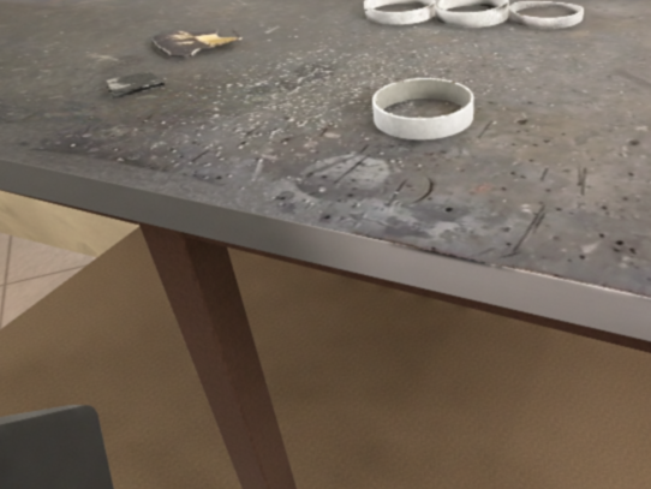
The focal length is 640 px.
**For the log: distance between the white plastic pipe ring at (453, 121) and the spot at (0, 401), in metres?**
1.08 meters

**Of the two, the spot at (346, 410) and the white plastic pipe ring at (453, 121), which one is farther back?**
the spot at (346, 410)

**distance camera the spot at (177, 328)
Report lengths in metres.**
1.33 meters

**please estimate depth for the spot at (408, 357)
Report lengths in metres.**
1.17 meters

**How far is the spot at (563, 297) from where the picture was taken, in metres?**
0.32 meters

